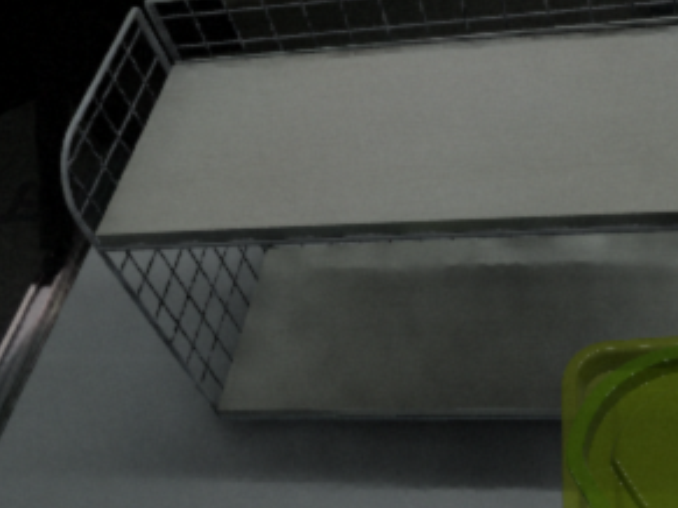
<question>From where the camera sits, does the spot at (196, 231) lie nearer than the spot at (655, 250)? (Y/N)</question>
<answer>Y.</answer>
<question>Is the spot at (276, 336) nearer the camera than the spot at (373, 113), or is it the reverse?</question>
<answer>The spot at (373, 113).</answer>
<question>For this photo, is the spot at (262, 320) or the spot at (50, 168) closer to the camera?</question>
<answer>The spot at (262, 320).</answer>
